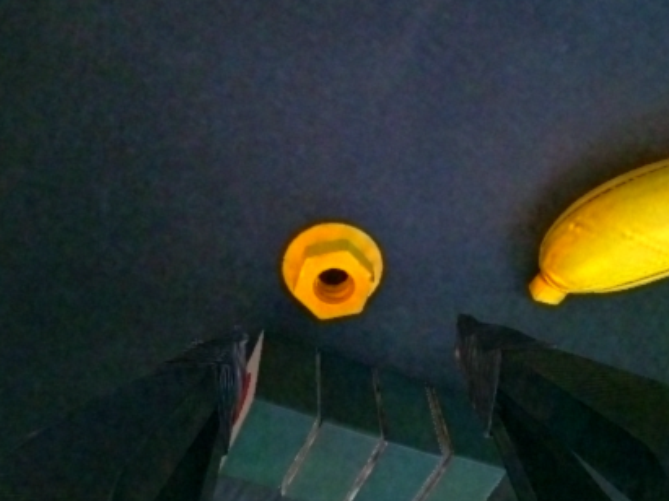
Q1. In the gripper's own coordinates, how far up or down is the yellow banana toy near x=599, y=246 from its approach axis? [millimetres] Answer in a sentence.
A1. The vertical component of the yellow banana toy near x=599, y=246's offset from the gripper axis, in the wrist image, is 16 mm up.

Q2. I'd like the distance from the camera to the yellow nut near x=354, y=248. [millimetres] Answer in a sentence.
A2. The yellow nut near x=354, y=248 has a depth from the camera of 181 mm.

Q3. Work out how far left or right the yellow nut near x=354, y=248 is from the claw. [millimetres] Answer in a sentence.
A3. To line the gripper up with the yellow nut near x=354, y=248, it needs to move 4 mm to the right.

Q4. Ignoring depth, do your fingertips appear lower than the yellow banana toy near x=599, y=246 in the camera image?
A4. Yes.

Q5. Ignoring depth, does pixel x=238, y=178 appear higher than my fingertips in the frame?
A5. Yes.

